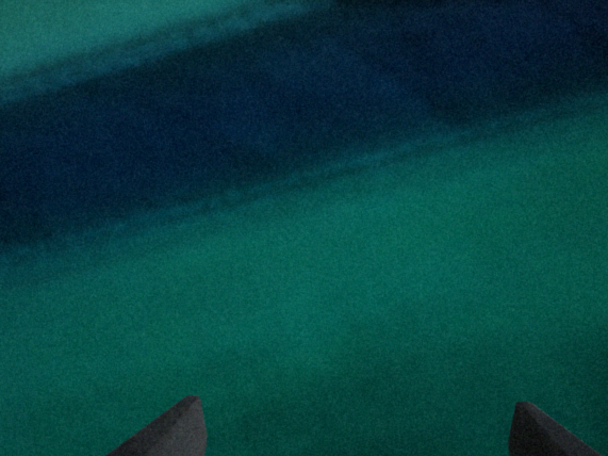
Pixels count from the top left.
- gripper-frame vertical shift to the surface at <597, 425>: down: 6 cm
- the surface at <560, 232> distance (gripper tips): 14 cm
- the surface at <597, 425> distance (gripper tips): 12 cm
